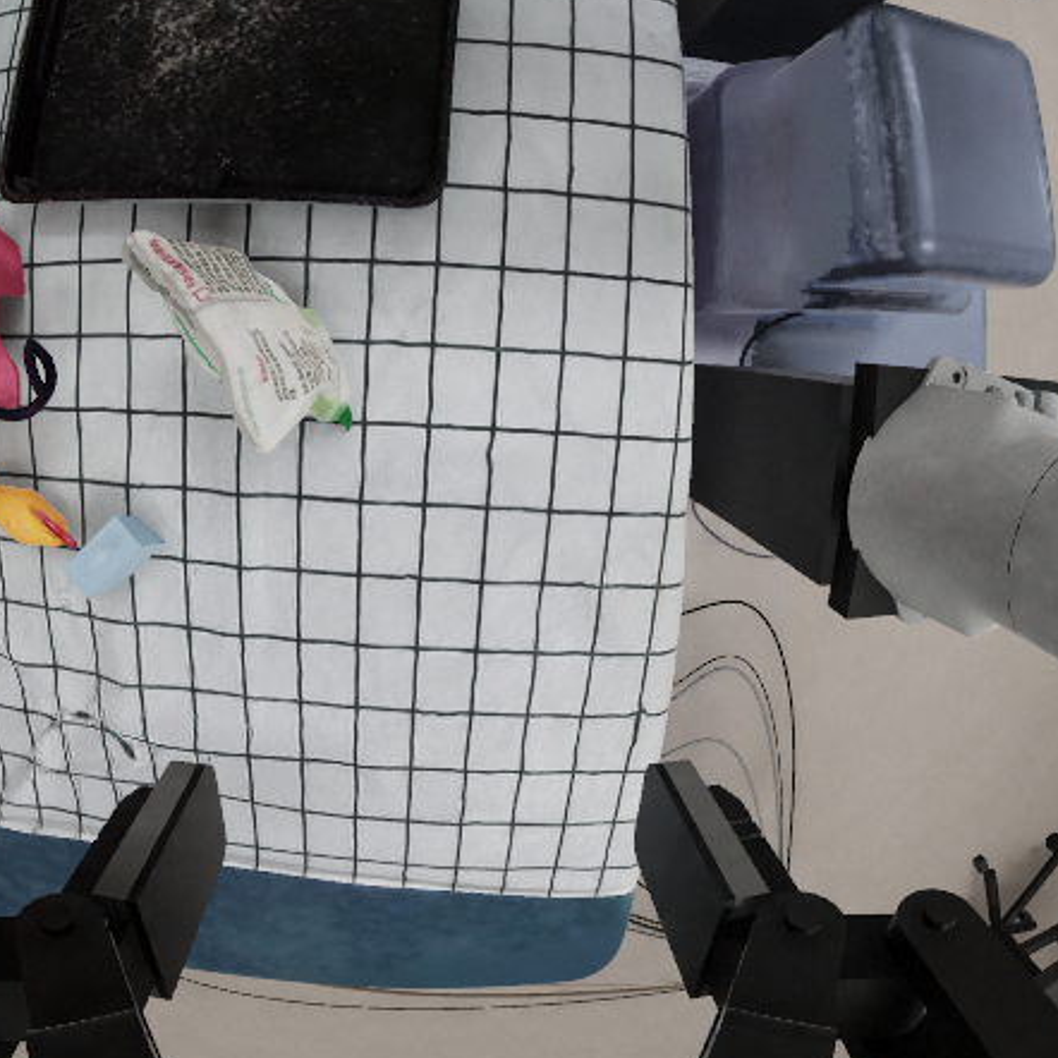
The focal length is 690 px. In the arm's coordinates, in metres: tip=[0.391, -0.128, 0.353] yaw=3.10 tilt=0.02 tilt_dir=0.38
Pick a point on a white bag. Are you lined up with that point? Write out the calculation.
White bag: at (302, 374)
Spot straight below the gripper: (438, 471)
Offset right in the image ≈ -0.060 m
Offset up in the image ≈ 0.064 m
Image right, in the arm's axes = (cos(yaw), sin(yaw)) = (cos(3.10), sin(3.10)) = (-0.999, 0.042)
Image up, in the arm's axes = (-sin(yaw), cos(yaw)) = (-0.042, -0.999)
Move = offset right × image right + offset up × image up = -0.060 × (-0.999, 0.042) + 0.064 × (-0.042, -0.999) = (0.057, -0.066) m
Target = tip + move = (0.391, -0.128) + (0.057, -0.066) = (0.448, -0.194) m
Distance to move = √(0.057² + (-0.066)²) = 0.087 m
Lined up (within 0.02 m)? 0.087 ≥ 0.02, so no
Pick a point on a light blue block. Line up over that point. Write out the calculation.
Light blue block: at (116, 549)
Spot straight below the gripper: (438, 471)
Offset right in the image ≈ -0.184 m
Offset up in the image ≈ -0.037 m
Image right, in the arm's axes = (cos(yaw), sin(yaw)) = (cos(3.10), sin(3.10)) = (-0.999, 0.042)
Image up, in the arm's axes = (-sin(yaw), cos(yaw)) = (-0.042, -0.999)
Move = offset right × image right + offset up × image up = -0.184 × (-0.999, 0.042) + (-0.037) × (-0.042, -0.999) = (0.185, 0.029) m
Target = tip + move = (0.391, -0.128) + (0.185, 0.029) = (0.576, -0.099) m
Distance to move = √(0.185² + 0.029²) = 0.187 m
Lined up before moving (within 0.02 m)? 0.187 ≥ 0.02, so no
